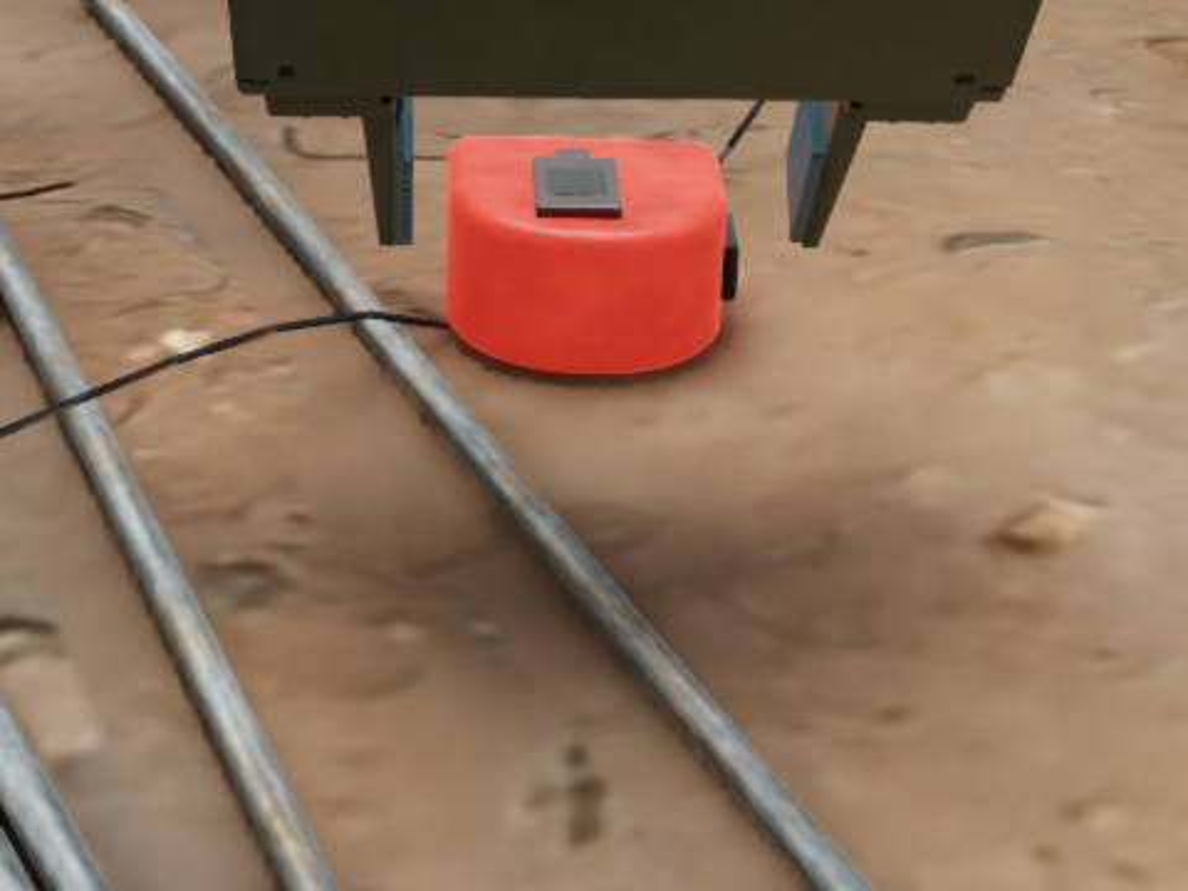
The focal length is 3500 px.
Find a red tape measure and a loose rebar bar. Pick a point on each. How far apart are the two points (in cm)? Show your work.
Red tape measure: pixel (634, 248), depth ~ 80.1 cm
Loose rebar bar: pixel (204, 652), depth ~ 66.4 cm
Offset in the image plane ~ 11.3 cm
Depth offset = 80.1 - 66.4 = 13.7 cm
Straight-line distance = sqrt(offset in the image plane**2 + depth offset**2) = sqrt(11.3**2 + 13.7**2) = 17.8 cm
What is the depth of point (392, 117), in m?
0.723
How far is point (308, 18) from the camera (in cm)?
66.2
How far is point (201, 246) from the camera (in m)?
0.879
